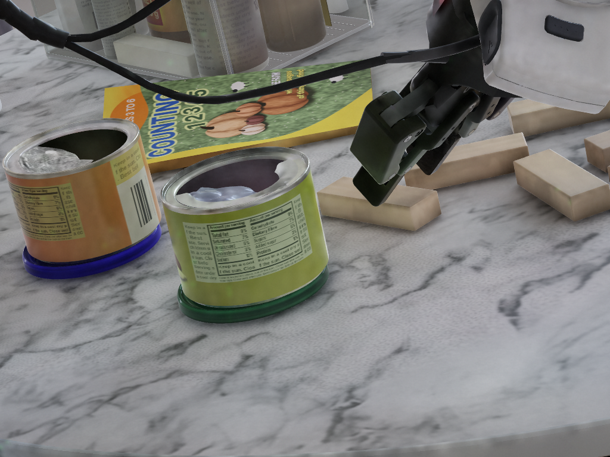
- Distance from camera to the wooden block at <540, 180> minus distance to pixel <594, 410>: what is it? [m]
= 0.230
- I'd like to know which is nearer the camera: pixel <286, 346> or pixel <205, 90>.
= pixel <286, 346>
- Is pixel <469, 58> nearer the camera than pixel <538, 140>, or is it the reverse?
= pixel <469, 58>
